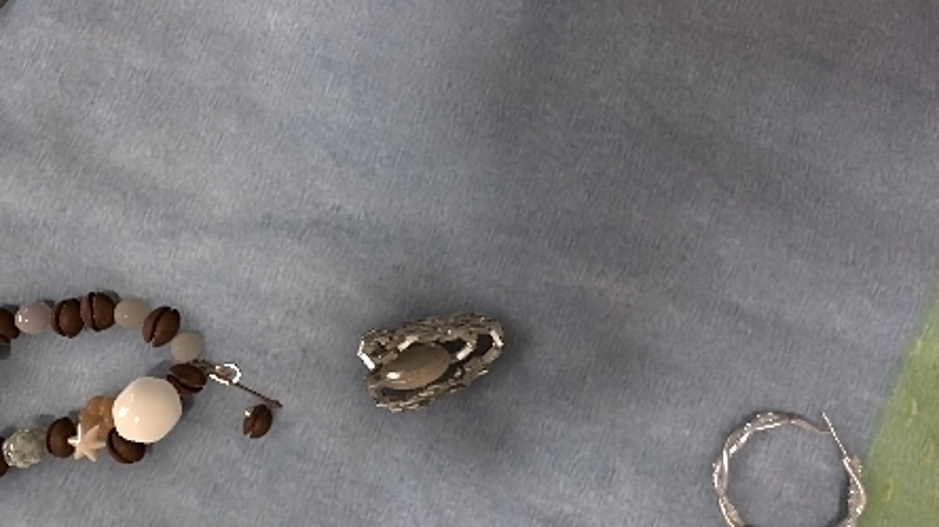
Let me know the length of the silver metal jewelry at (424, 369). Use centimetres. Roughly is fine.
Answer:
~4 centimetres
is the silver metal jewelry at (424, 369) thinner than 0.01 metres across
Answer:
No
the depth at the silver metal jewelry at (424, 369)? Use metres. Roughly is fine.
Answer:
~0.15 metres
